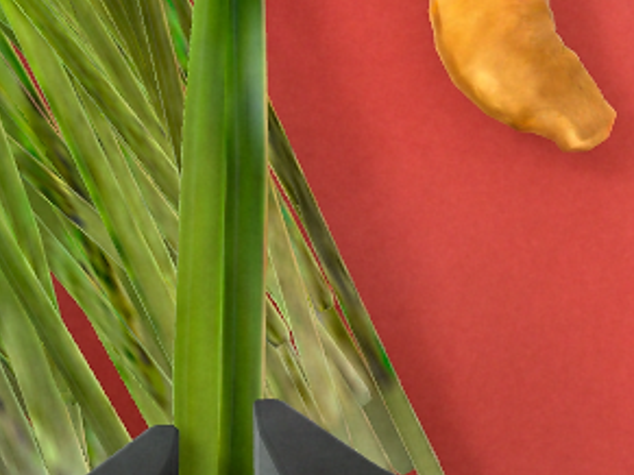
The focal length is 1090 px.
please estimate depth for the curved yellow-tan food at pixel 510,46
189 mm
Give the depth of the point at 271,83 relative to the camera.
203 mm
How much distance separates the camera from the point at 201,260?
106 mm
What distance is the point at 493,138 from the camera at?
204 mm
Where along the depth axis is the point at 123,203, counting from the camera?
170 mm
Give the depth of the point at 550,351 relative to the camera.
198 mm
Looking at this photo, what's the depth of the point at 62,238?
189 mm
